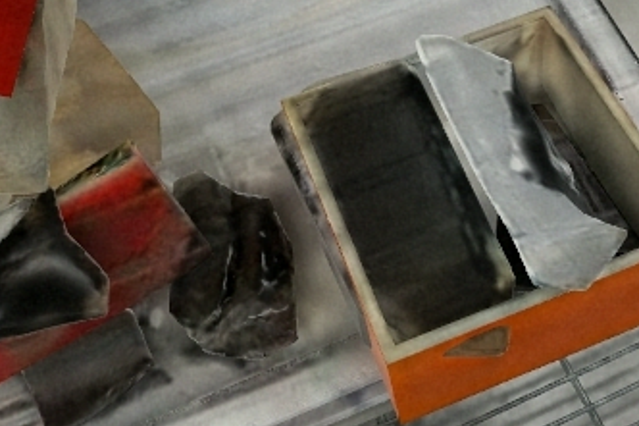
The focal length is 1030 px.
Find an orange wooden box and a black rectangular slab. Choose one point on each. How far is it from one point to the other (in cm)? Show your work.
Orange wooden box: at (624, 292), depth ≈ 39.9 cm
Black rectangular slab: at (403, 249), depth ≈ 39.7 cm
Difference across the image ≈ 8.7 cm
Depth difference = 39.9 - 39.7 = 0.2 cm
Distance = sqrt(difference across the image^2 + depth difference^2) = sqrt(8.7^2 + 0.2^2) = 8.7 cm
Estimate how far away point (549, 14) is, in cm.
46.5
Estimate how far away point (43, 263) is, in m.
0.362
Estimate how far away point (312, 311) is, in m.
0.447
